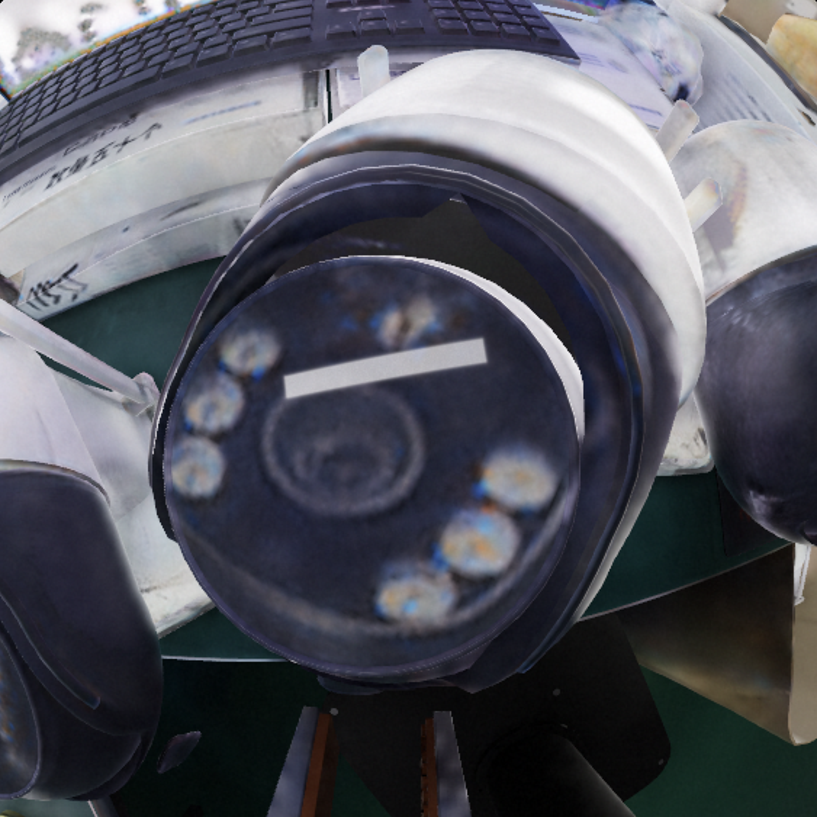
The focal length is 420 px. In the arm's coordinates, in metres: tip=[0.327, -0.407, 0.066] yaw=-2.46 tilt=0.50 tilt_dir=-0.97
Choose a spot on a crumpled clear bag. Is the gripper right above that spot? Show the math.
Crumpled clear bag: at (658, 48)
Going straight down, the gripper lands at: (383, 632)
Gap right in the picture ~ 0.194 m
Gap up in the picture ~ 0.383 m
Picture right, in the arm's axes = (cos(yaw), sin(yaw)) = (cos(-2.46), sin(-2.46)) = (-0.777, -0.630)
Picture up, in the arm's axes = (-sin(yaw), cos(yaw)) = (0.630, -0.777)
Move = gap right * picture right + gap up * picture up = 0.194 * (-0.777, -0.630) + 0.383 * (0.630, -0.777) = (0.091, -0.420) m
Goal = tip + move = (0.327, -0.407) + (0.091, -0.420) = (0.418, -0.827) m
Length of the move = sqrt(0.091**2 + (-0.420)**2) = 0.430 m
Lined up (within 0.02 m)? 0.430 >= 0.02, so no
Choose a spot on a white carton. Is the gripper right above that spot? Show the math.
White carton: at (131, 183)
Going straight down, the gripper lands at: (383, 632)
Gap right in the picture ~ -0.147 m
Gap up in the picture ~ 0.238 m
Picture right, in the arm's axes = (cos(yaw), sin(yaw)) = (cos(-2.46), sin(-2.46)) = (-0.777, -0.630)
Picture up, in the arm's axes = (-sin(yaw), cos(yaw)) = (0.630, -0.777)
Move = gap right * picture right + gap up * picture up = -0.147 * (-0.777, -0.630) + 0.238 * (0.630, -0.777) = (0.264, -0.092) m
Goal = tip + move = (0.327, -0.407) + (0.264, -0.092) = (0.591, -0.499) m
Length of the move = sqrt(0.264**2 + (-0.092)**2) = 0.280 m
Lined up (within 0.02 m)? 0.280 >= 0.02, so no
